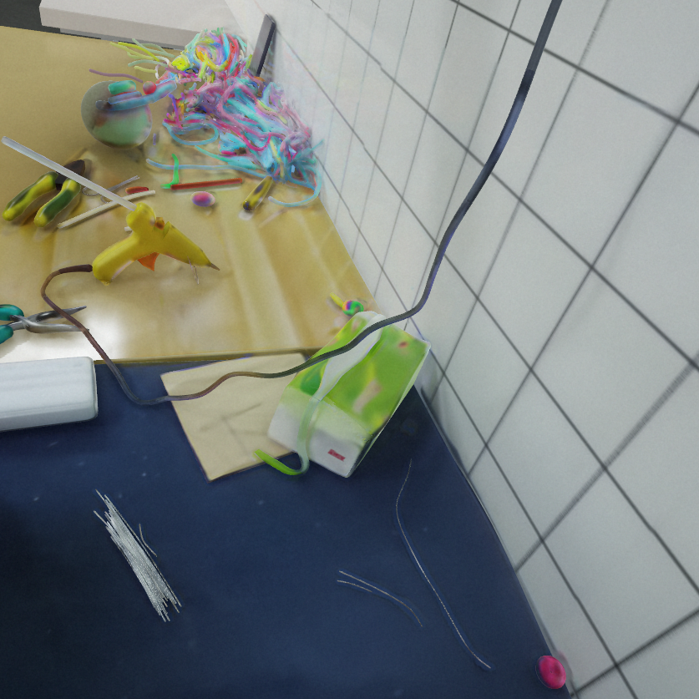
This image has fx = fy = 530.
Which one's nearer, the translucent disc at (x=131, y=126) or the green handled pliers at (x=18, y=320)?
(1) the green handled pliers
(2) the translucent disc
(1) the green handled pliers

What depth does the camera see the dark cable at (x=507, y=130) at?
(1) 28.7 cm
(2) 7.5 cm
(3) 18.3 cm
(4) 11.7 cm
(1) 28.7 cm

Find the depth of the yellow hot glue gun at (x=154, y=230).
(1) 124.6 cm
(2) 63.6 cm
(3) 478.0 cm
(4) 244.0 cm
(2) 63.6 cm

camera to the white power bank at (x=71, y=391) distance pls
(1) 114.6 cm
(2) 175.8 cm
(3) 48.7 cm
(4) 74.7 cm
(3) 48.7 cm

